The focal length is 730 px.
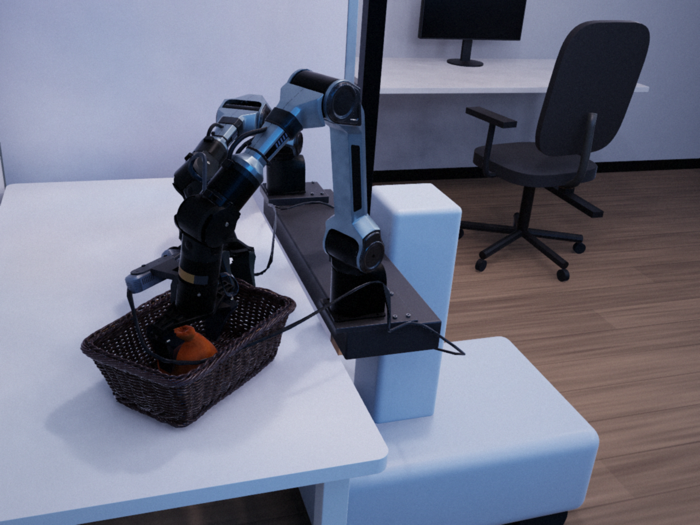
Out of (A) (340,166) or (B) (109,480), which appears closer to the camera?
(B) (109,480)

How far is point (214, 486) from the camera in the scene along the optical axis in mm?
920

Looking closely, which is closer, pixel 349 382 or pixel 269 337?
pixel 269 337

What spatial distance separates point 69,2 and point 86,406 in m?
1.133

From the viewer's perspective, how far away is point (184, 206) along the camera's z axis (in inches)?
38.62

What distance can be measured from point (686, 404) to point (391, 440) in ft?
4.277

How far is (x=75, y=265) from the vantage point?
4.756 feet

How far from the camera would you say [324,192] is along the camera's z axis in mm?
1830

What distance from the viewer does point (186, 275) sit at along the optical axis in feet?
3.321

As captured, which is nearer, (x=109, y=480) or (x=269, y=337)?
(x=109, y=480)

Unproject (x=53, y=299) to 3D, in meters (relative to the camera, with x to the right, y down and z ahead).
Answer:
(-0.536, 0.067, 1.322)

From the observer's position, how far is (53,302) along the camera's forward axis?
1.313 meters

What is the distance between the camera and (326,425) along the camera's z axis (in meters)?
1.044

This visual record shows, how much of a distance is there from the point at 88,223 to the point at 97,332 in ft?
2.160

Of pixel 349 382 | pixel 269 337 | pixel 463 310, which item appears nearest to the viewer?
pixel 269 337

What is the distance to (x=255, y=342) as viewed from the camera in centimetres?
105.9

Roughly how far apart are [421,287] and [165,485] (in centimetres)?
81.7

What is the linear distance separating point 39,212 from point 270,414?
0.927 meters

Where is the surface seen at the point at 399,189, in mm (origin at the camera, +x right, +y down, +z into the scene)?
(110, -162, 1622)

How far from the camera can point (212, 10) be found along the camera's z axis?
1864 millimetres

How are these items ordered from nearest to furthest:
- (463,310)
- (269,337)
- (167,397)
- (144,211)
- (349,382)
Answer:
1. (167,397)
2. (269,337)
3. (349,382)
4. (144,211)
5. (463,310)

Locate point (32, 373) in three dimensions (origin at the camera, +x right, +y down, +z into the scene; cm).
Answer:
(-48.3, 16.9, 111.2)

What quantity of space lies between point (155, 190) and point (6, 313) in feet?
2.160
